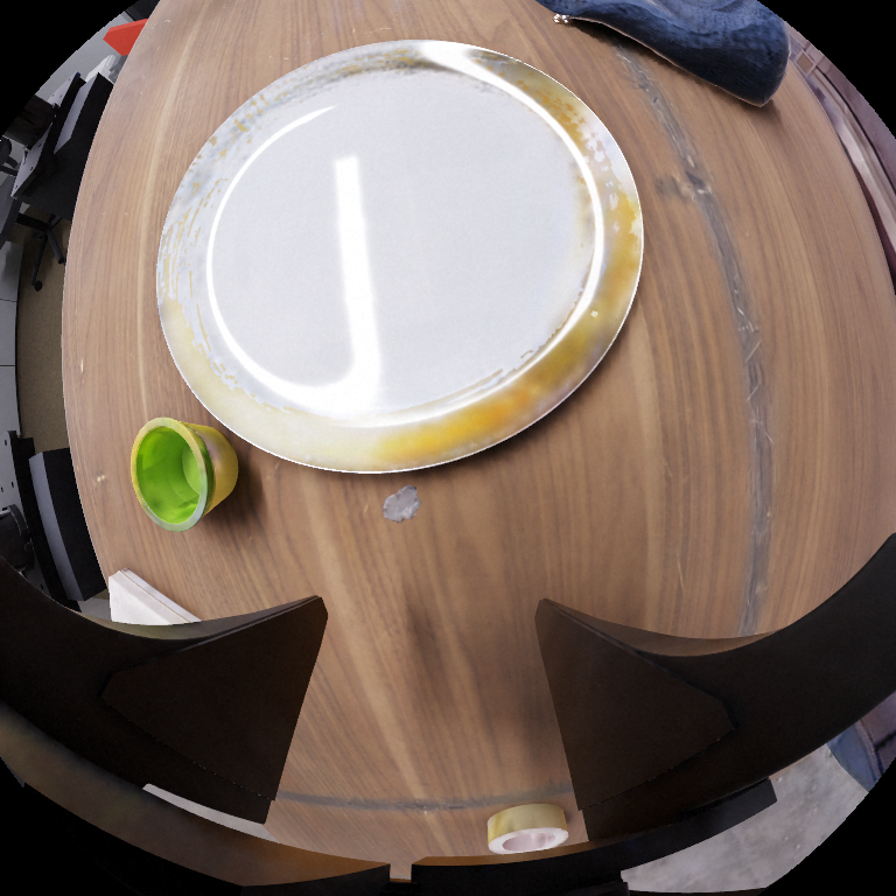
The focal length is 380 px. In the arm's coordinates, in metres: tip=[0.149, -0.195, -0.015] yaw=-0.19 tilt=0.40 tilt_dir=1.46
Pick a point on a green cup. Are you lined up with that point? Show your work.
Green cup: pixel (174, 484)
Where the gripper would land: (439, 542)
Error right in the picture: about -0.148 m
Error up in the picture: about 0.028 m
Picture right, in the arm's axes = (cos(yaw), sin(yaw)) = (cos(-0.19), sin(-0.19)) = (0.982, -0.189)
Picture up, in the arm's axes = (-sin(yaw), cos(yaw)) = (0.189, 0.982)
Move = error right * picture right + error up * picture up = -0.148 * (0.982, -0.189) + 0.028 * (0.189, 0.982) = (-0.140, 0.055) m
Goal = tip + move = (0.149, -0.195) + (-0.140, 0.055) = (0.009, -0.140) m
Length of the move = sqrt((-0.140)^2 + 0.055^2) = 0.150 m
Lined up (within 0.02 m)? 0.150 >= 0.02, so no
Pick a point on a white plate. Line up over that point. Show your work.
White plate: pixel (384, 295)
Where the gripper would land: (439, 542)
Error right in the picture: about -0.026 m
Error up in the picture: about 0.120 m
Picture right, in the arm's axes = (cos(yaw), sin(yaw)) = (cos(-0.19), sin(-0.19)) = (0.982, -0.189)
Picture up, in the arm's axes = (-sin(yaw), cos(yaw)) = (0.189, 0.982)
Move = error right * picture right + error up * picture up = -0.026 * (0.982, -0.189) + 0.120 * (0.189, 0.982) = (-0.003, 0.123) m
Goal = tip + move = (0.149, -0.195) + (-0.003, 0.123) = (0.146, -0.072) m
Length of the move = sqrt((-0.003)^2 + 0.123^2) = 0.123 m
Lined up already (within 0.02 m)? 0.123 >= 0.02, so no
